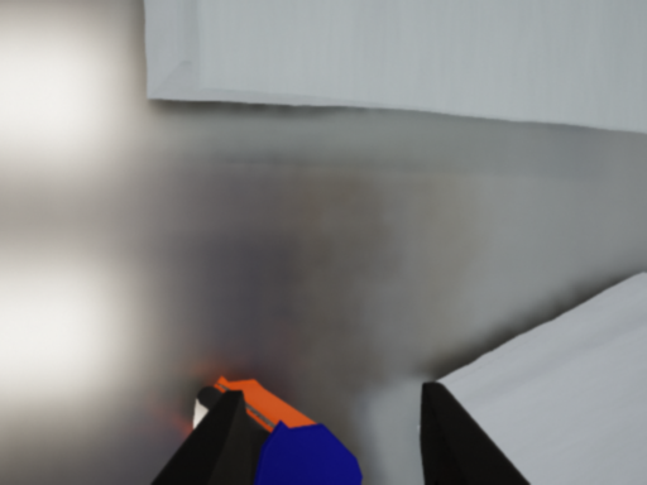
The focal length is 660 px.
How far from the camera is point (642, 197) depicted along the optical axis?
0.362 meters

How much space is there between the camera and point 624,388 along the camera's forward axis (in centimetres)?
31.5

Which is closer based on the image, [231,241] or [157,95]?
[157,95]

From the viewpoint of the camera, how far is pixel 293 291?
0.282 meters

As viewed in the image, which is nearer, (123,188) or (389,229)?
(123,188)

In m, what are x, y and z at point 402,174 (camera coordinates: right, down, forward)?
(0.036, -0.031, 0.302)

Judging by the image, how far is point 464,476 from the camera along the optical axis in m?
0.077

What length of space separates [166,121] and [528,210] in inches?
7.15

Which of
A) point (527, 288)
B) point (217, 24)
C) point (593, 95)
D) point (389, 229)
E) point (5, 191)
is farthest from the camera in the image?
point (527, 288)

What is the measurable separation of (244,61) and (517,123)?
17.4 centimetres

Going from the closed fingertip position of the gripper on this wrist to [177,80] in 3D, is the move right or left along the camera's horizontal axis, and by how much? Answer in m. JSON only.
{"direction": "left", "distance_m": 0.051}

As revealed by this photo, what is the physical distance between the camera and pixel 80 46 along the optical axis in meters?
0.247

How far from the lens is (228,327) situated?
27.0 centimetres

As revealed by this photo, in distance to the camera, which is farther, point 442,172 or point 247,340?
point 442,172

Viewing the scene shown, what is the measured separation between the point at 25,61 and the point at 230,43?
0.293 feet

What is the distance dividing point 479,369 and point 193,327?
0.132m

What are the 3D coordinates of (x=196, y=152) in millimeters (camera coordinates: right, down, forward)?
(-51, -36, 265)

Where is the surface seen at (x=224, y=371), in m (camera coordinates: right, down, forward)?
(-0.040, 0.053, 0.270)

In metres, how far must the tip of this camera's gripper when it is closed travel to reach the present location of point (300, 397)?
0.178

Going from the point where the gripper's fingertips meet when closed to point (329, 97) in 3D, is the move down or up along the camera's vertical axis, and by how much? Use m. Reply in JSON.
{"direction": "up", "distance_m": 0.075}

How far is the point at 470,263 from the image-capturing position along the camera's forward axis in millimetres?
317

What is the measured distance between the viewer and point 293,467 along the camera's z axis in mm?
202

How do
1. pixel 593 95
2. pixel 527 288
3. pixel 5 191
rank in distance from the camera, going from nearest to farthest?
pixel 5 191 → pixel 593 95 → pixel 527 288

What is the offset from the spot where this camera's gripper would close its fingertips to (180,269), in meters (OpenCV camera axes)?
(-0.058, -0.018, 0.153)

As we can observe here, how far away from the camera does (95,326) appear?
0.250m

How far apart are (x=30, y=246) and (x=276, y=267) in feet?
0.310

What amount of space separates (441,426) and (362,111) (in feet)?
0.724
